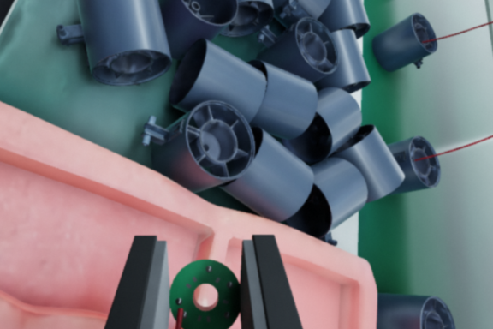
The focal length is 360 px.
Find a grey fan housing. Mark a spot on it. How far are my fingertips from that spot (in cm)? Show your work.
Where the fingertips would meet: at (204, 271), depth: about 11.4 cm
Grey fan housing: at (191, 136), depth: about 23.2 cm
Ahead = object depth - fingertip depth = 23.2 - 11.4 = 11.8 cm
Right of the fingertips: about -1.0 cm
Down from the fingertips: about -4.9 cm
Straight-line distance = sqrt(ahead^2 + right^2 + down^2) = sqrt(11.8^2 + (-1.0)^2 + (-4.9)^2) = 12.8 cm
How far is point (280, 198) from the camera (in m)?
0.256
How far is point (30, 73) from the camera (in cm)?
23.2
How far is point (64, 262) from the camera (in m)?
0.203
